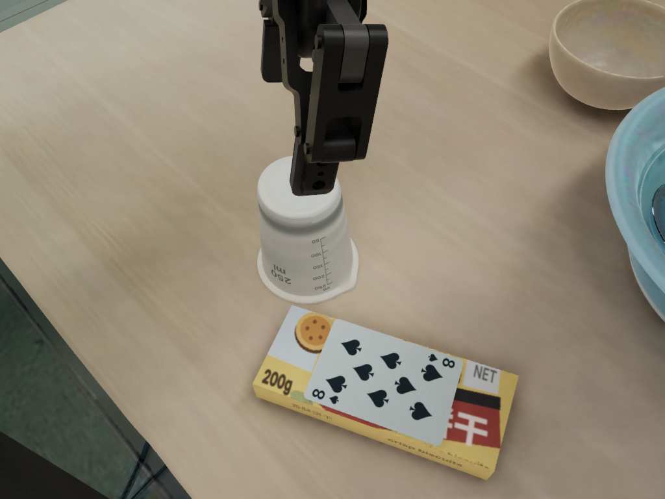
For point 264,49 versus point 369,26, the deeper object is point 264,49.
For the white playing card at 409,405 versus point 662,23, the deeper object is point 662,23.
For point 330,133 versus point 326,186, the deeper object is point 326,186.
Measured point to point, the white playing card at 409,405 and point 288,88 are 19.8 cm apart.
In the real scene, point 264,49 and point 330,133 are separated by 11.2 cm, point to point.
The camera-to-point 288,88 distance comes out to 25.3 cm.
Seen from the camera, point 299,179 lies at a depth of 28.4 cm.
